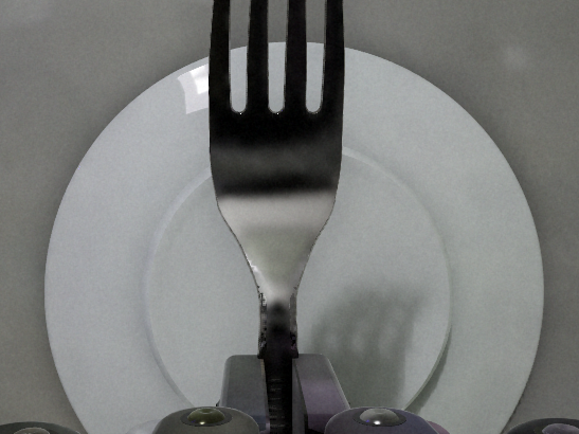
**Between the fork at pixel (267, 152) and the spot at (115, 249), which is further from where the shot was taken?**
the spot at (115, 249)

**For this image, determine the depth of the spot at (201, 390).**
about 16.4 centimetres

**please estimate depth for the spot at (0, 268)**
about 17.4 centimetres

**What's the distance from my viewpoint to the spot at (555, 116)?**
about 18.6 centimetres

